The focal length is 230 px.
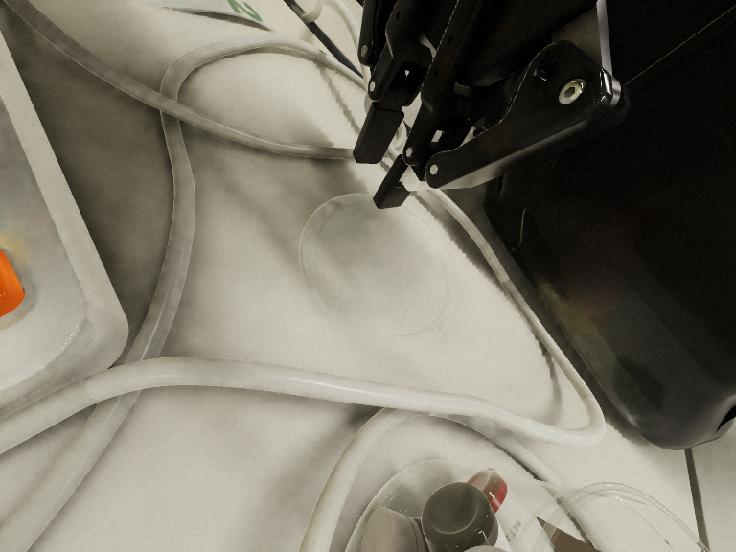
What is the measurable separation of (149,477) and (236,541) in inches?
1.44

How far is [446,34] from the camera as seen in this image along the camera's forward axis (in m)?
0.080

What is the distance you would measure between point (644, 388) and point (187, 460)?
27.5 cm

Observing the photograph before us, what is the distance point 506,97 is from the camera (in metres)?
0.279

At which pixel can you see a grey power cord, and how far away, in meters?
(467, 411), 0.092 meters

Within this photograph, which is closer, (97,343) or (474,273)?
(97,343)

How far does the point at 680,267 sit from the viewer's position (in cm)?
13.4

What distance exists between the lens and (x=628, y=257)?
0.147 meters

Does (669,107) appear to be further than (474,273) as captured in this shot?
No

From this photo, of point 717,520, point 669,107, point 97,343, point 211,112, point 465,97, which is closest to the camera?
point 97,343

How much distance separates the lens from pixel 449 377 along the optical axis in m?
0.141

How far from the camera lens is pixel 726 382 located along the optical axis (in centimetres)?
14.4

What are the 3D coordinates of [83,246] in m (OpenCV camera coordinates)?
(-0.100, -0.010, 0.080)

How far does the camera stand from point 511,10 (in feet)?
0.224

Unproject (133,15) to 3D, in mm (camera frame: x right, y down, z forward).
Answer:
(-164, -182, 159)

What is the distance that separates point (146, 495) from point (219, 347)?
0.048 meters

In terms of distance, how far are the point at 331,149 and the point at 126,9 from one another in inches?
6.59

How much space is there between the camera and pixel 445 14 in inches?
3.33
